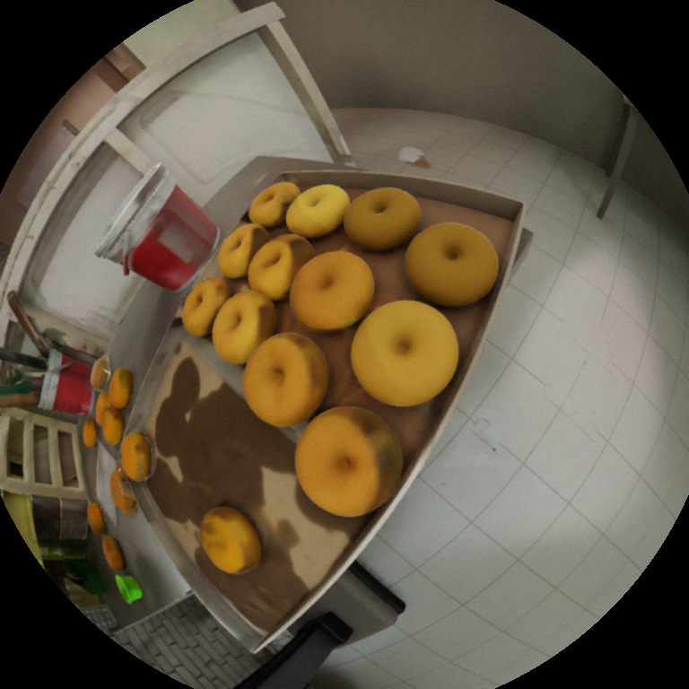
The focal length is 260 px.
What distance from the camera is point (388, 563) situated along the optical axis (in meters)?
0.75

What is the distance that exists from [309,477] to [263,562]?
0.480ft

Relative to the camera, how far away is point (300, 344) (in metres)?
0.23

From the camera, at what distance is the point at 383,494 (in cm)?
16.5

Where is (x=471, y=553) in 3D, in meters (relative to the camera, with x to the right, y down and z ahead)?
(0.470, 0.773, 0.657)

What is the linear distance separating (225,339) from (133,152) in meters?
0.56

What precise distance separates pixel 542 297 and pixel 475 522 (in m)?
0.94

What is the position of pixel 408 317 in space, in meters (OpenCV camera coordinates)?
(0.050, -0.021, 0.197)

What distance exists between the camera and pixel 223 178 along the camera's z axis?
1.943 feet

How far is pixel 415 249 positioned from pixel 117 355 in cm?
70.5

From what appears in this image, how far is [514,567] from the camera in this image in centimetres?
56.2

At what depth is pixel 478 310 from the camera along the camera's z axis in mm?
214

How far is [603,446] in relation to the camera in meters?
0.58

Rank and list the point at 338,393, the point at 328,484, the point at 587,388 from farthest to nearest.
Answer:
1. the point at 587,388
2. the point at 338,393
3. the point at 328,484

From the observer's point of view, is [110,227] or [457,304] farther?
[110,227]

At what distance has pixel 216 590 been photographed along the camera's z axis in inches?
7.90

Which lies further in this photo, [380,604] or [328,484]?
[380,604]
